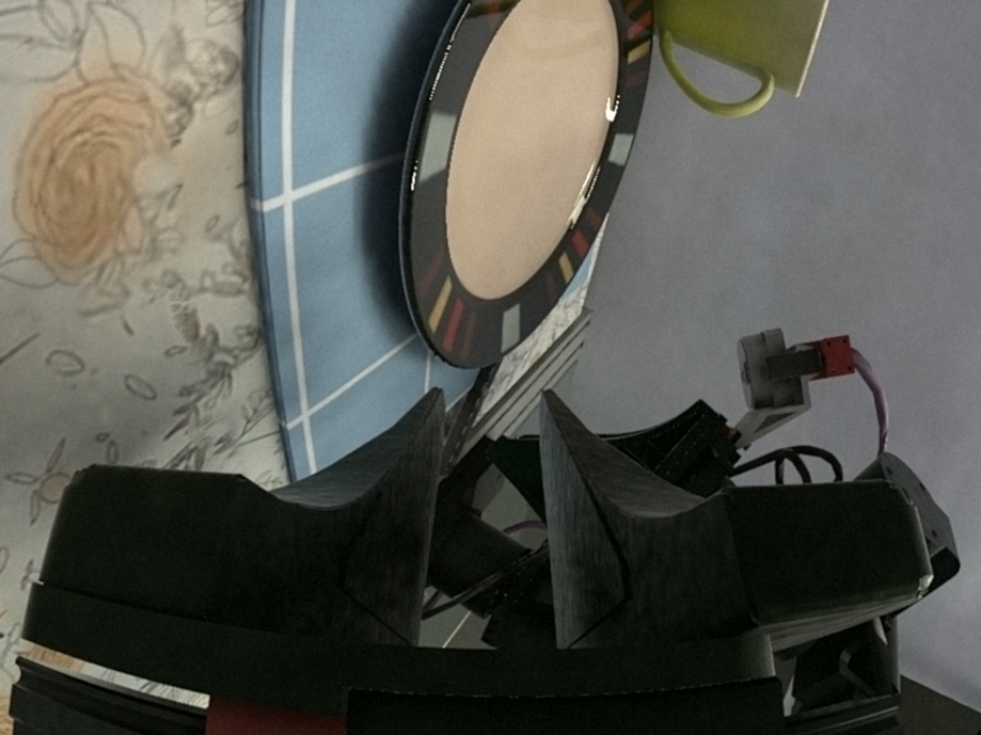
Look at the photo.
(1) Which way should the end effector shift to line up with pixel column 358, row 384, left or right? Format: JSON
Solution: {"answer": "left"}
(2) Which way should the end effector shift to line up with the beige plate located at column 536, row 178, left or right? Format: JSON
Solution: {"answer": "right"}
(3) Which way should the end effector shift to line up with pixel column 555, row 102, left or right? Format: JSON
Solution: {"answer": "right"}
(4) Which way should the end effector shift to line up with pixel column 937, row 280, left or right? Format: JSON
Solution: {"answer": "right"}
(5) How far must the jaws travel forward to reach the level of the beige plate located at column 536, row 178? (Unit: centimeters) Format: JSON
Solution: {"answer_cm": 13.7}
